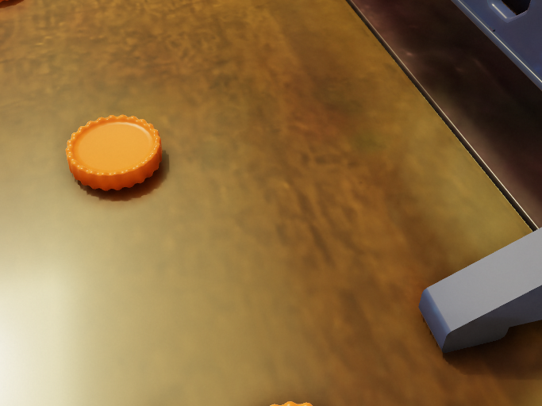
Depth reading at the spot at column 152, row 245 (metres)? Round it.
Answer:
0.20
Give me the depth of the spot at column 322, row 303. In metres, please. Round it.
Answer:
0.19
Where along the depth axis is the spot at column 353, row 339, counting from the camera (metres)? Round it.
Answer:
0.18
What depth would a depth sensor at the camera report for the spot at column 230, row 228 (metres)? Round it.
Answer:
0.21
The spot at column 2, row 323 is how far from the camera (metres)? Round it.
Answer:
0.18
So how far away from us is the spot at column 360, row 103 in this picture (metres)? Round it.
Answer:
0.25
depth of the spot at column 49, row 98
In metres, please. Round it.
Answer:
0.25
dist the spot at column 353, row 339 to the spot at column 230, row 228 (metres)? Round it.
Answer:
0.05
